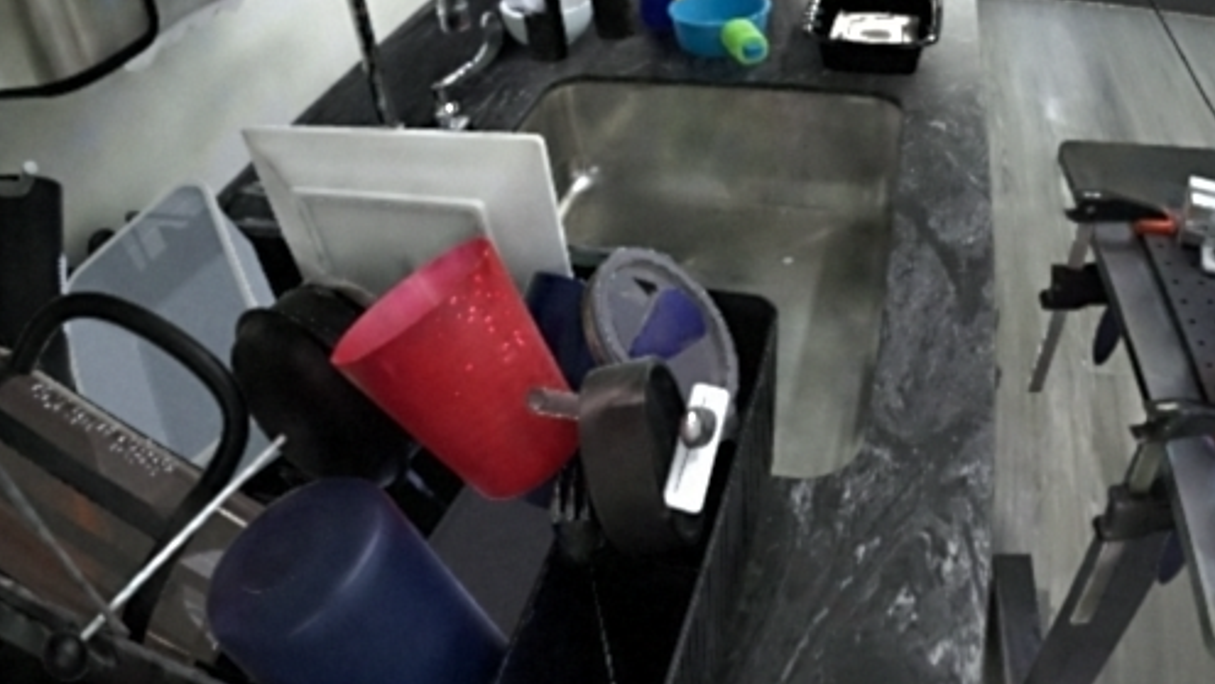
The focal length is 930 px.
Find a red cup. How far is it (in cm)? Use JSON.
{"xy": [459, 346], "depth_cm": 33.0}
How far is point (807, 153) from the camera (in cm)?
102.1
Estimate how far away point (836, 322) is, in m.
0.882
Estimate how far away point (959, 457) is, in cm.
55.7
